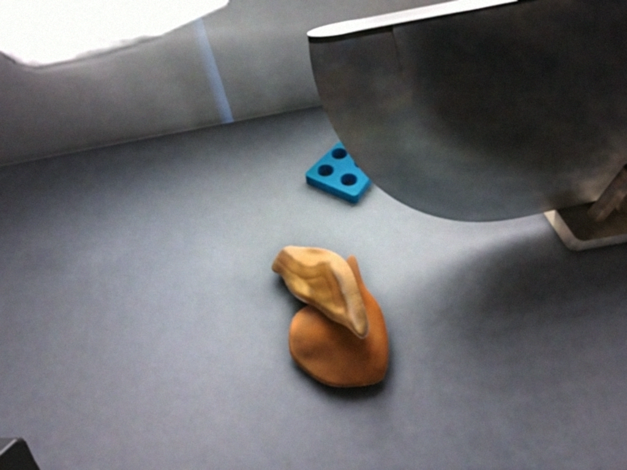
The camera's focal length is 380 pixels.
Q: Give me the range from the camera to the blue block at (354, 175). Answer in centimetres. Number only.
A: 26.2
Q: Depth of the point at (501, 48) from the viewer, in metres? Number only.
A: 0.130
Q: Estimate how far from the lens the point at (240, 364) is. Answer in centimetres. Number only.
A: 19.6
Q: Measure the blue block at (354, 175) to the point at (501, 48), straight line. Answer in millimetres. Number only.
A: 139
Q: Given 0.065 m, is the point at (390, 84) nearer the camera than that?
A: Nope
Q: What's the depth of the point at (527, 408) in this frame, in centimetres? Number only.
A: 17.4
